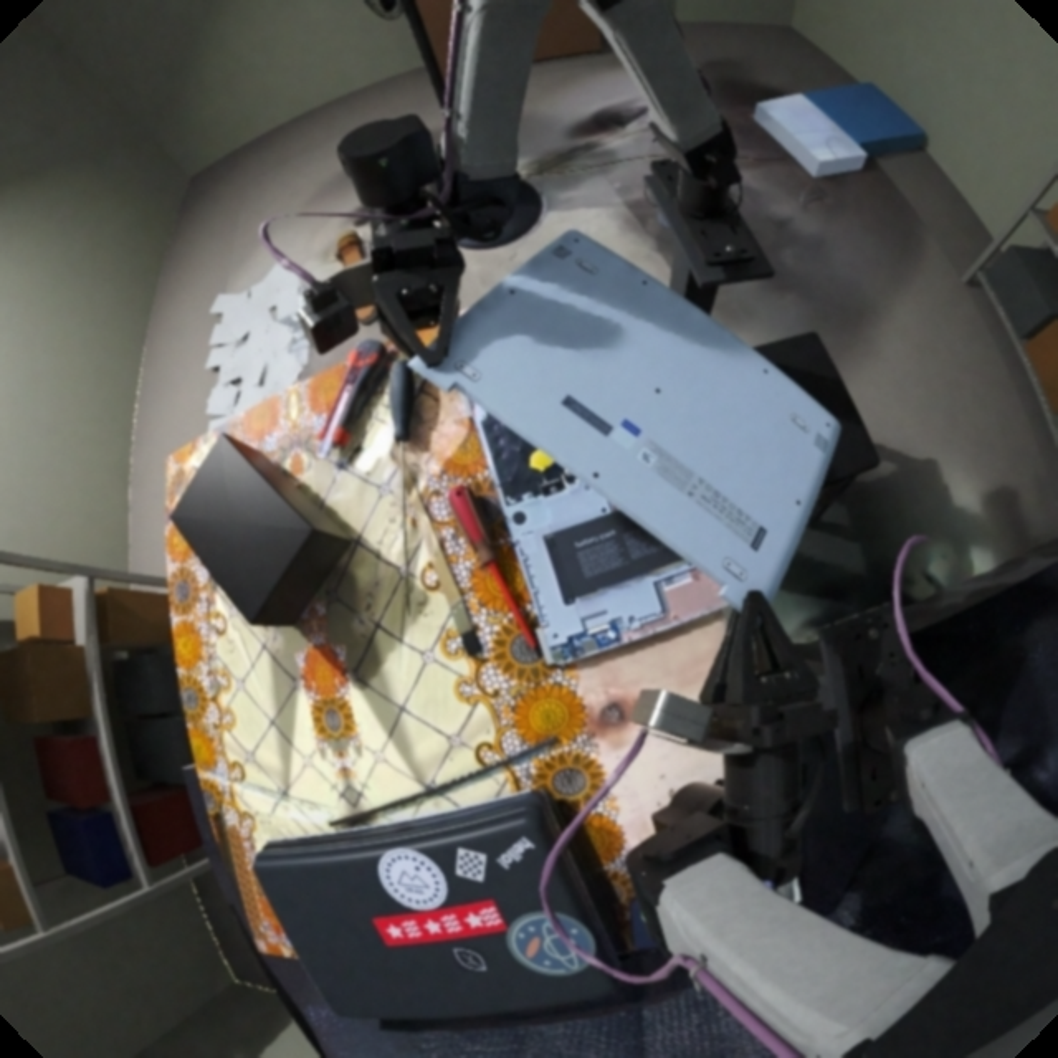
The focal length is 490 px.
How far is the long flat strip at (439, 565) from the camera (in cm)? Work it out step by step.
Physical size ~ 20.7 cm
Endpoints: (405, 479), (475, 654)
Apparent size = sqrt((475 - 405)**2 + (654 - 479)**2) = 188 px
Depth = focal length * physical size / apparent size = 490 * 20.7 / 188 = 54.0 cm
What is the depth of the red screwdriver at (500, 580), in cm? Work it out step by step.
Physical size ~ 19.3 cm
Endpoints: (454, 487), (539, 657)
Apparent size = sqrt((539 - 454)**2 + (657 - 487)**2) = 190 px
Depth = focal length * physical size / apparent size = 490 * 19.3 / 190 = 49.8 cm
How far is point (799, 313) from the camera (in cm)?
142.3
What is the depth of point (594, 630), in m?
0.474
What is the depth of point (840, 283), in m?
1.418
